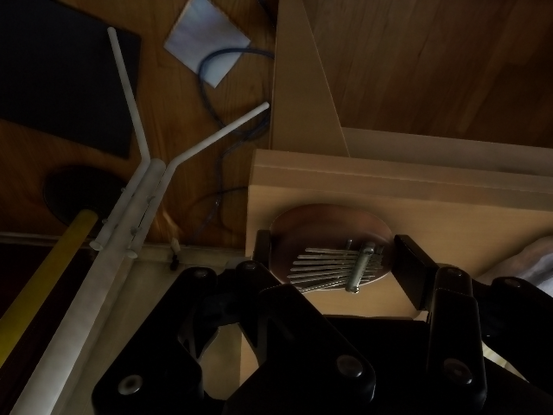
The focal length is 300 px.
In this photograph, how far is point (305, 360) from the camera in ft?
0.249

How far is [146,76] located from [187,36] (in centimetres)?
16.6

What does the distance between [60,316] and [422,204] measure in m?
1.276

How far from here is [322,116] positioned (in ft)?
0.801

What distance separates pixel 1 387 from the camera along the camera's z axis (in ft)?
2.901

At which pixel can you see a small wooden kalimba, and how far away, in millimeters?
(357, 235), 149 millimeters

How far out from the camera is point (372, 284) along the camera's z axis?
0.678ft

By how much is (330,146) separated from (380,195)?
0.215ft

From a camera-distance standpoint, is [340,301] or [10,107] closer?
[340,301]

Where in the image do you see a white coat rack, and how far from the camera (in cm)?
(127, 209), 56.0 cm

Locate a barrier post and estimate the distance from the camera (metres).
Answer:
(92, 189), 1.051 metres

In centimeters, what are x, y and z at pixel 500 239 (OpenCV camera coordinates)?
(12.9, 1.9, 17.6)

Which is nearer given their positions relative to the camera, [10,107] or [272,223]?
[272,223]

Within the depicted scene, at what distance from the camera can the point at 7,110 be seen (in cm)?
91.2

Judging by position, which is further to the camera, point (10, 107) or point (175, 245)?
point (175, 245)

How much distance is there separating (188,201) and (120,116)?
14.31 inches

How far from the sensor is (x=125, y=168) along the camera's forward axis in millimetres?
1047

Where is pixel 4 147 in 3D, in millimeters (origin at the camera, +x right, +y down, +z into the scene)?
(-893, -197, 1001)

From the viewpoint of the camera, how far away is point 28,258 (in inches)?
47.99

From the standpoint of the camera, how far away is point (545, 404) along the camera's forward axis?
2.74 inches
